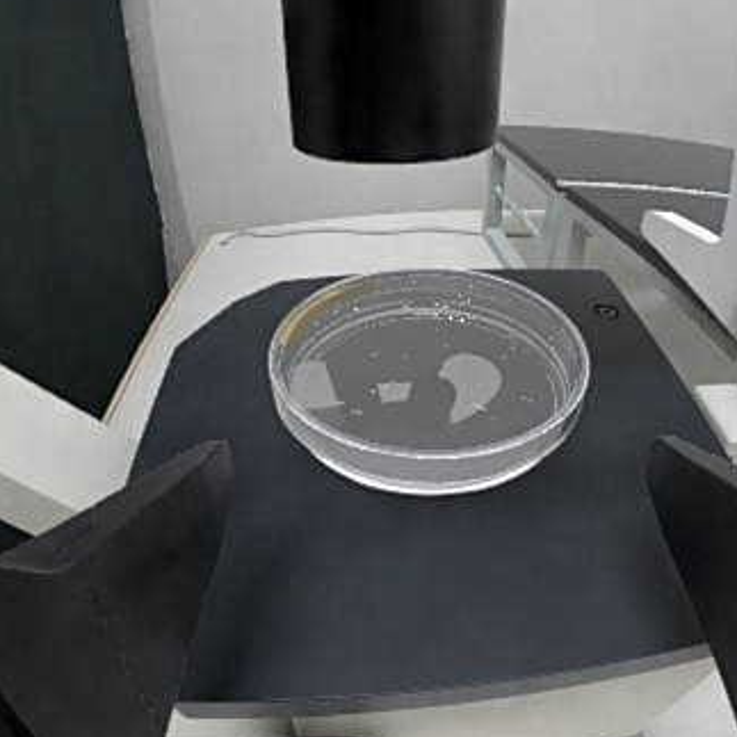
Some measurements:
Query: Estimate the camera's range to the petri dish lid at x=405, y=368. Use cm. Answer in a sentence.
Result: It's 15.1 cm away.
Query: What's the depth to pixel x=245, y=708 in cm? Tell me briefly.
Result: About 10.1 cm.
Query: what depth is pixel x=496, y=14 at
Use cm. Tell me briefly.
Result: Somewhere near 9.3 cm.
